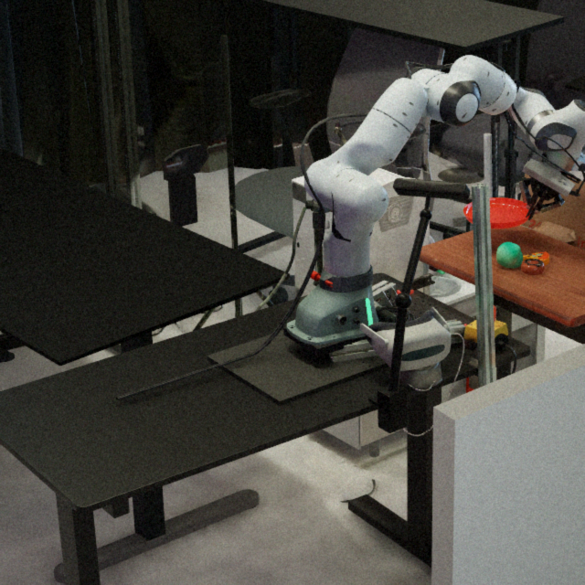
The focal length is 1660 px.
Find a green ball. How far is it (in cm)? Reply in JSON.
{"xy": [515, 260], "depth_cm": 428.5}
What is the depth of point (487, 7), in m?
5.660
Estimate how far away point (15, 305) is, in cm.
426.6
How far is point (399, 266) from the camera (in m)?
4.678
